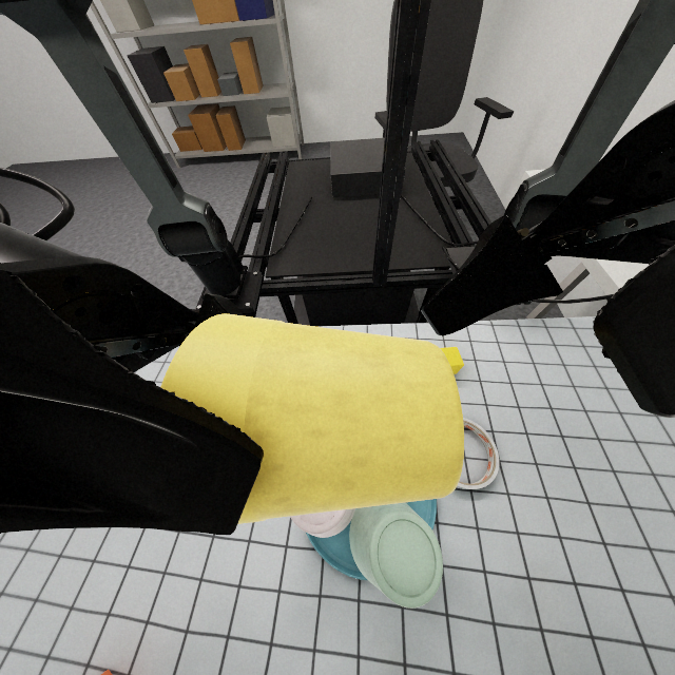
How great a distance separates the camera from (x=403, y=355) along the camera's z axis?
0.246 feet

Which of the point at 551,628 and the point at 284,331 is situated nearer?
the point at 284,331

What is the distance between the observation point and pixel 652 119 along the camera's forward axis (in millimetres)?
80

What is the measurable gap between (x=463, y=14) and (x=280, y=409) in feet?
6.708

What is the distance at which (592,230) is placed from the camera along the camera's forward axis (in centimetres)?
10.8

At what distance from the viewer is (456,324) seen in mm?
141

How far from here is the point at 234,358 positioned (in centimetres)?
6.8

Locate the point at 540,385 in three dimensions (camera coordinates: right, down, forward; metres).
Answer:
(0.328, 0.077, 0.383)

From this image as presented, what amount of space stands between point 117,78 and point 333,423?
0.438 metres

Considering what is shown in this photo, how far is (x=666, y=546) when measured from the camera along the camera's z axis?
0.899 feet

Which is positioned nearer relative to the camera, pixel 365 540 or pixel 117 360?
pixel 117 360

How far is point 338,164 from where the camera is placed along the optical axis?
76.9cm

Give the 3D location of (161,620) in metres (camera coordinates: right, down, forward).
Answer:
(-0.196, 0.315, 0.265)

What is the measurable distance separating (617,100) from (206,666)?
76.9 centimetres

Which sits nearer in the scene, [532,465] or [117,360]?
[117,360]

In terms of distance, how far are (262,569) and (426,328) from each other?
0.428m

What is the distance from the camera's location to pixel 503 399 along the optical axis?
0.375 meters
